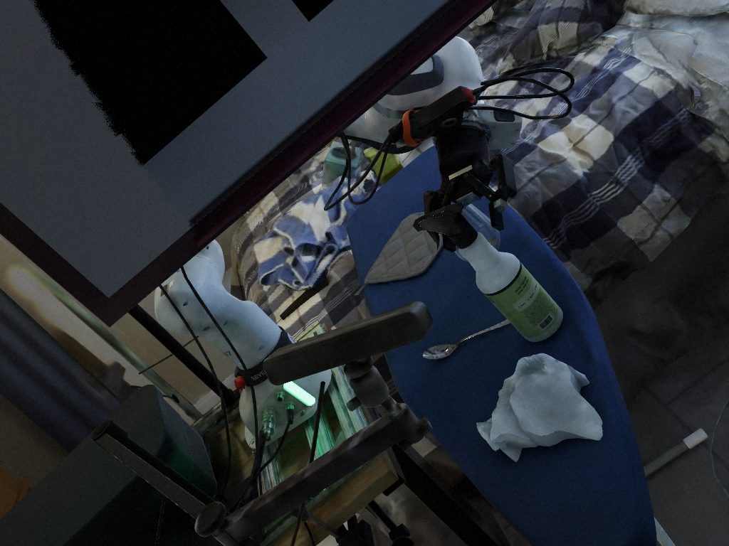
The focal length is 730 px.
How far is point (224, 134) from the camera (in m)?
0.509
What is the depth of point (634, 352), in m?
2.046
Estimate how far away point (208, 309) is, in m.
1.219
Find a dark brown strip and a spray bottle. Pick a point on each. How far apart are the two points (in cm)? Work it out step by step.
Dark brown strip: pixel (288, 310), depth ~ 214.7 cm
Spray bottle: pixel (519, 301), depth ~ 101.2 cm
Offset across the image ~ 44.2 cm
Depth offset = 214.7 - 101.2 = 113.5 cm
Distance = sqrt(offset across the image**2 + depth offset**2) = sqrt(44.2**2 + 113.5**2) = 121.8 cm
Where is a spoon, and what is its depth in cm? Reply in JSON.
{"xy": [440, 352], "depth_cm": 120.3}
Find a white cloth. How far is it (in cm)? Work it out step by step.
Position in the image: (552, 414)
Edge pixels: (522, 358), (545, 446)
Apparent size = sqrt((545 - 522)**2 + (446 - 358)**2) = 91 px
True size ~ 11.6 cm
Distance from the camera = focal length * true size / apparent size = 730 * 11.6 / 91 = 93.1 cm
